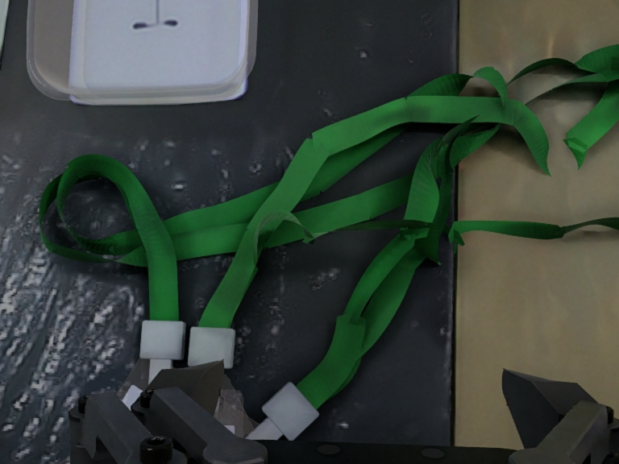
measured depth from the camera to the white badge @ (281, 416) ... 33.0 centimeters
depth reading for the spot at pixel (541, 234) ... 36.1 centimeters
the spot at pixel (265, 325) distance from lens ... 35.7 centimeters
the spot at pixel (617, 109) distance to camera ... 37.1 centimeters
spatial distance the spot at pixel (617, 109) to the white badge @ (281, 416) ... 23.6 centimeters
